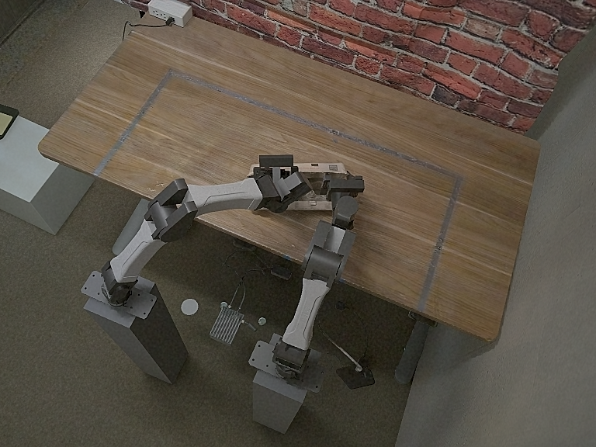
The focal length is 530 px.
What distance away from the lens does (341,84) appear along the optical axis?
1846mm

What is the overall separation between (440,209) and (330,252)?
0.614 m

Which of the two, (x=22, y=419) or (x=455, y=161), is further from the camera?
(x=22, y=419)

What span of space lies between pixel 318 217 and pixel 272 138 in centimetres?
32.0

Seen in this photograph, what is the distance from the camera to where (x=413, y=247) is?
62.32 inches

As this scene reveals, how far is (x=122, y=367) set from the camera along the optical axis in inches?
86.61

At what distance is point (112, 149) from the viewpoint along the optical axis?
5.432 feet

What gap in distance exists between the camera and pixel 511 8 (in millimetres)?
1489

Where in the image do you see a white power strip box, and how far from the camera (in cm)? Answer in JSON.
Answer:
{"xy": [172, 7], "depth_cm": 188.5}

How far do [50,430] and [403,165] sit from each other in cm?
168.9

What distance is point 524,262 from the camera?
5.020 feet

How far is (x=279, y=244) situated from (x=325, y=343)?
90.4 centimetres

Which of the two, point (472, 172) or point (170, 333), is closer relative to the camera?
point (472, 172)

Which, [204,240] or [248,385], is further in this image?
[204,240]

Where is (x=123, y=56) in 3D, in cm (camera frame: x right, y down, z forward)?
(-60.3, -57.8, 182.8)

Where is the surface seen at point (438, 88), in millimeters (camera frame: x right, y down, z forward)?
(475, -457, 1794)

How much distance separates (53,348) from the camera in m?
2.214

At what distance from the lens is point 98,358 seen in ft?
7.244
